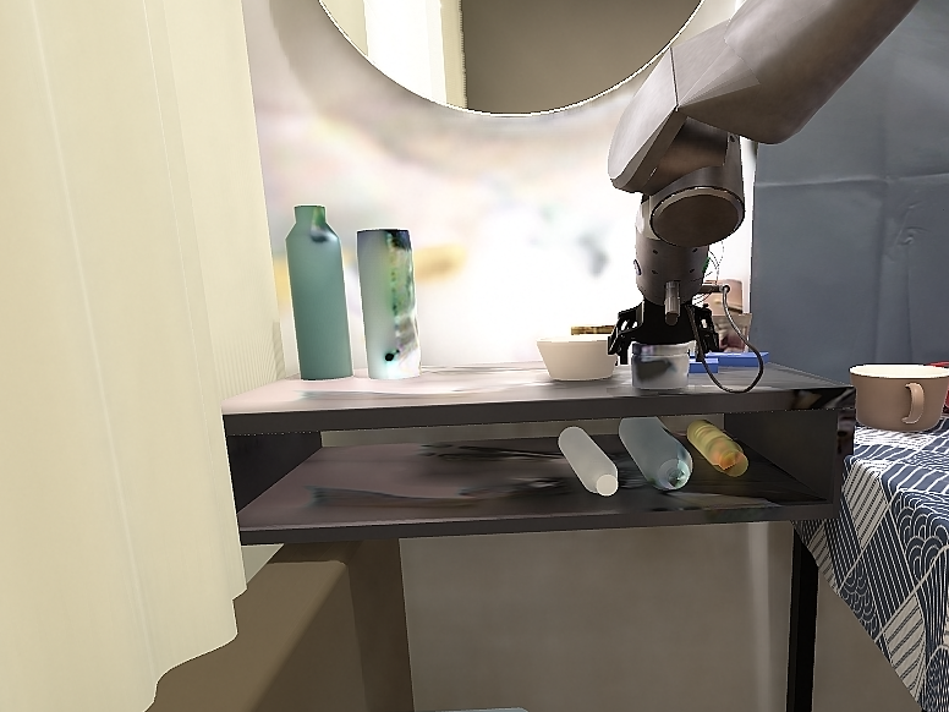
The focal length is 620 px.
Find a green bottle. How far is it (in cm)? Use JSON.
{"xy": [321, 284], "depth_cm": 82.9}
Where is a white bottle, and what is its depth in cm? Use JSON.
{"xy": [570, 442], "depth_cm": 80.2}
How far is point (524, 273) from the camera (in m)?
0.95
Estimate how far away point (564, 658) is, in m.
1.08
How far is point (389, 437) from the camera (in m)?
1.01
